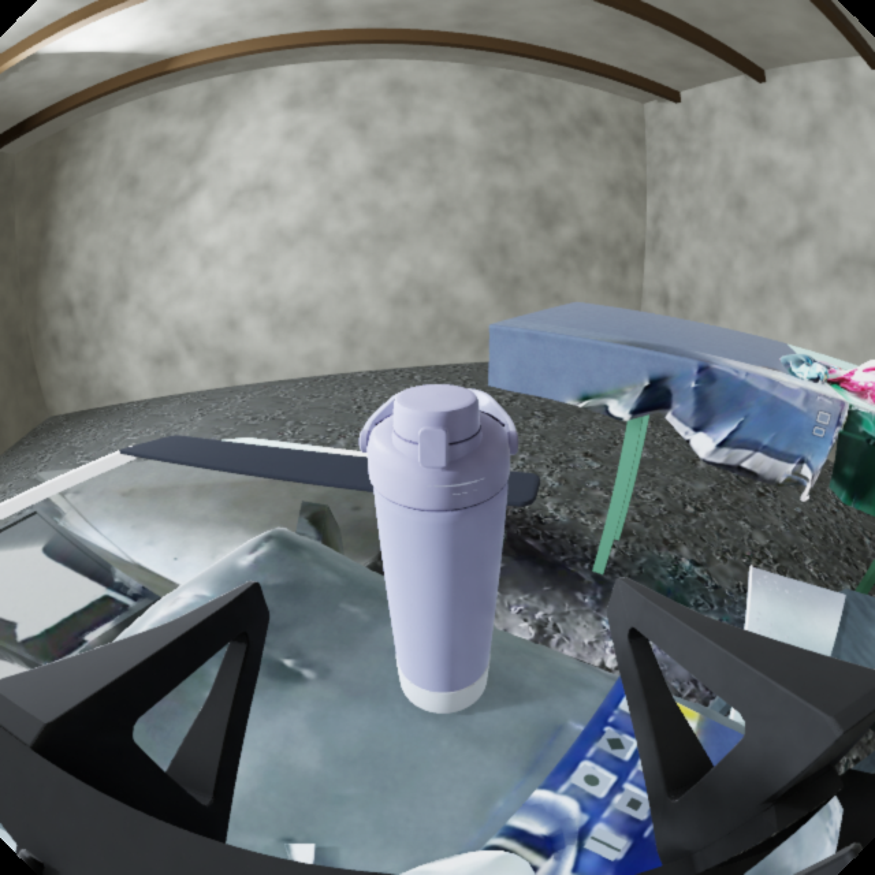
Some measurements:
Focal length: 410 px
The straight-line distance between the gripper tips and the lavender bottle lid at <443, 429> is 7 cm.
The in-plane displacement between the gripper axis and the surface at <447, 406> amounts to 0 cm to the right and 3 cm up.
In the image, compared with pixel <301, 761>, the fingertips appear higher.
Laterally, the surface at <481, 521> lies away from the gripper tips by 2 cm to the right.
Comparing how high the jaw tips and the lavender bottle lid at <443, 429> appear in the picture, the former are lower.
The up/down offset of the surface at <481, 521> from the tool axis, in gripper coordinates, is 2 cm down.
